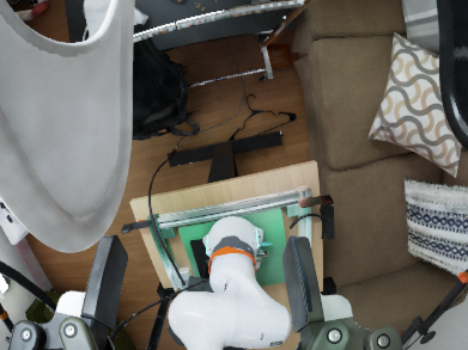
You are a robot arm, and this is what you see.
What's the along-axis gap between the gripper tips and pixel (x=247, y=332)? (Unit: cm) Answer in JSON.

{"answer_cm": 3.3}

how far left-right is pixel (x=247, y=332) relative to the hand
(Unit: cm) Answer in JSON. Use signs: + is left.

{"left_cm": -6.1}

